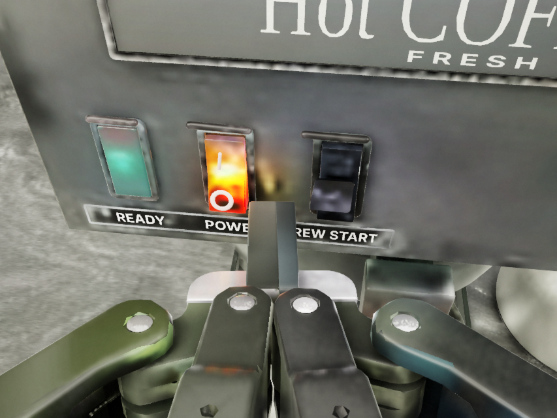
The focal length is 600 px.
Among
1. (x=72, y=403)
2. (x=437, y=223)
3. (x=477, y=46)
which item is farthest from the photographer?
(x=437, y=223)

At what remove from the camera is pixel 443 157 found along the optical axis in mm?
150

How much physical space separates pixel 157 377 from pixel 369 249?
0.088 metres

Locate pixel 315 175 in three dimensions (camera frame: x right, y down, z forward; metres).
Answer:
(0.010, -0.009, 0.156)

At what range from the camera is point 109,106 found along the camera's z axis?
14.9 cm

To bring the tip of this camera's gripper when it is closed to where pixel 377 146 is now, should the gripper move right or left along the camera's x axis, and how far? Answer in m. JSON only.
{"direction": "right", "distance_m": 0.026}

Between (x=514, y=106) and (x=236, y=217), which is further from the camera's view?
(x=236, y=217)

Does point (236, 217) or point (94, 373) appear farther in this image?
point (236, 217)

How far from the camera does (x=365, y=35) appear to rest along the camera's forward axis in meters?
0.123

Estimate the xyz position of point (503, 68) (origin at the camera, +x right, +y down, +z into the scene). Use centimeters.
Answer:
(4.7, -2.9, 12.6)

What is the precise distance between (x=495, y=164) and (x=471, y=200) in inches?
0.52

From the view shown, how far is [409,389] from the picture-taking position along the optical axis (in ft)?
0.364

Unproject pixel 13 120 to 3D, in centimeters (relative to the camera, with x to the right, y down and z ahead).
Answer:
(-34.0, -11.3, 76.2)

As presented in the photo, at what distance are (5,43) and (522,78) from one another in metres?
0.116

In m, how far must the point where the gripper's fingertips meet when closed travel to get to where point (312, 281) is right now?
0.034

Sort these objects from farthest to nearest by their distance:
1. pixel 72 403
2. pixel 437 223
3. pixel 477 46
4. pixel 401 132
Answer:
pixel 437 223 → pixel 401 132 → pixel 477 46 → pixel 72 403

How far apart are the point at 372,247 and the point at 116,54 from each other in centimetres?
9.1

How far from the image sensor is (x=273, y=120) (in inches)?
5.77

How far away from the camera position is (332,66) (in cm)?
12.9

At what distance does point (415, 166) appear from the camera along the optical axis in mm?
153

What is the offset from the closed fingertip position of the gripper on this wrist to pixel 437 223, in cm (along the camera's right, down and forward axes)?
(4.6, -0.4, 0.8)

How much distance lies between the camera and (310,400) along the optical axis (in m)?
0.088

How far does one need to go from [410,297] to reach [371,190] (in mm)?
38

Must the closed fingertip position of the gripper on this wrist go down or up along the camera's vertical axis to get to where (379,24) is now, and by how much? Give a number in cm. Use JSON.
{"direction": "up", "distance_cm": 4.5}

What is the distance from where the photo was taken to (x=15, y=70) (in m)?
0.143

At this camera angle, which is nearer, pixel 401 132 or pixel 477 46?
pixel 477 46
